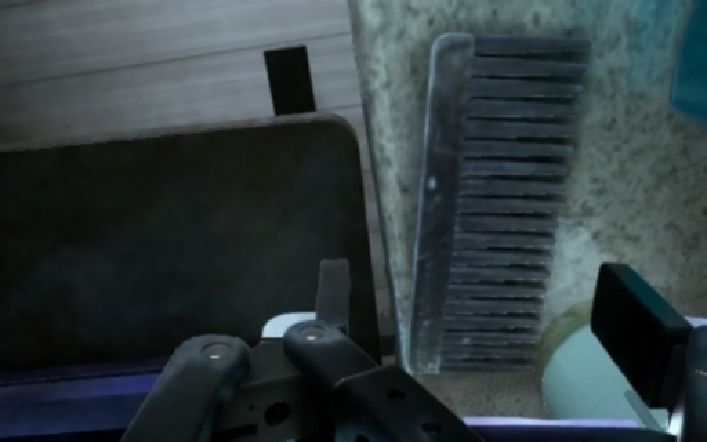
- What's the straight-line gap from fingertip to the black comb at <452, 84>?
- 87 millimetres
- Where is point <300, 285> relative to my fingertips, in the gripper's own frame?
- left: 70 millimetres / down: 96 millimetres / forward: 189 millimetres
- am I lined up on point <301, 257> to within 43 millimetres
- no
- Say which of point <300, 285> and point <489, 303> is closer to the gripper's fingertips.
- point <489, 303>
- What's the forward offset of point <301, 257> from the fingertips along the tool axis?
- 189 millimetres
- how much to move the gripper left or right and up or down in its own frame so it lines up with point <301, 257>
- left: 68 millimetres / down: 76 millimetres
